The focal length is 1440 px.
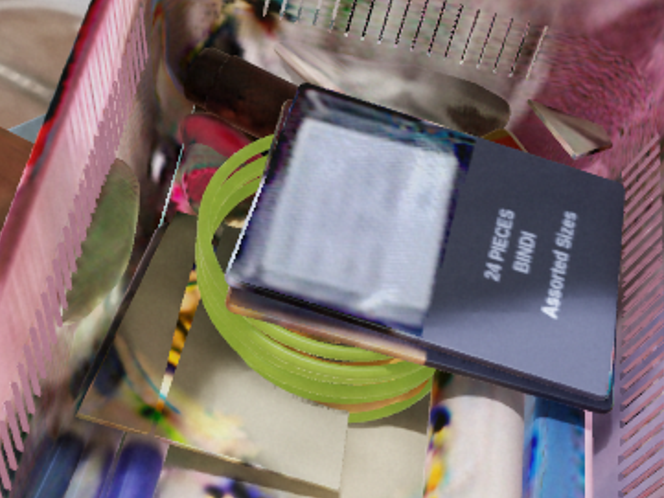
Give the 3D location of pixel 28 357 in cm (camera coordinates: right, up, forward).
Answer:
(-6.1, -2.2, 28.8)

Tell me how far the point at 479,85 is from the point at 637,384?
10.3cm

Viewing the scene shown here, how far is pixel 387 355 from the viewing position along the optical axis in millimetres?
316

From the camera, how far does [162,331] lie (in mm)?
327

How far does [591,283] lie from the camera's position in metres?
0.334

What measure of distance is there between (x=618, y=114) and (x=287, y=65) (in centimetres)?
8.9

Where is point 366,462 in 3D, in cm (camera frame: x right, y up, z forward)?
(0.8, -4.8, 33.0)

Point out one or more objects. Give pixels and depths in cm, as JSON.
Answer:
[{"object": "dark blue bindi packet", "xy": [328, 221], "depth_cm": 32.9}, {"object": "small white cylinder", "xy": [492, 451], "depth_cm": 31.3}]

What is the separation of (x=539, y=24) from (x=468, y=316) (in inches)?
3.76

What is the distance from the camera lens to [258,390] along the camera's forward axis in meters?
0.326

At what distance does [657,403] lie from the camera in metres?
0.313

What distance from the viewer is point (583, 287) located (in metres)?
0.333

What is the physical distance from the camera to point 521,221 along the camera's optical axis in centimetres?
34.1

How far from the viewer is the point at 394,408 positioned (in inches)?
13.22
